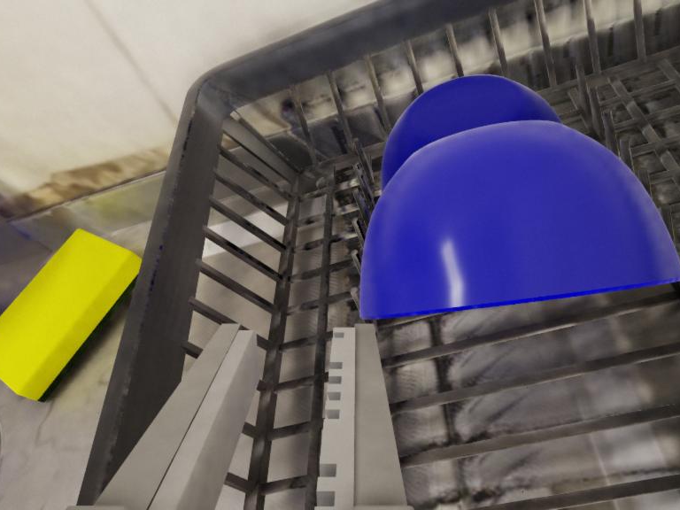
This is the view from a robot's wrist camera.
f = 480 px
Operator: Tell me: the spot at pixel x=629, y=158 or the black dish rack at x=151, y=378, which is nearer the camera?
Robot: black dish rack at x=151, y=378
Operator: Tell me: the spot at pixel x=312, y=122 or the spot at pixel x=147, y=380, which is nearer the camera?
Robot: spot at pixel x=147, y=380
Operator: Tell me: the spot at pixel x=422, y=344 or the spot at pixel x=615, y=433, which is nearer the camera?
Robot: spot at pixel x=615, y=433
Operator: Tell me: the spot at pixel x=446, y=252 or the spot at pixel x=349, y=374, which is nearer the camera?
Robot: spot at pixel x=349, y=374
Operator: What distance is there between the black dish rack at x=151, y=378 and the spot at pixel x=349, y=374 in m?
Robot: 0.134
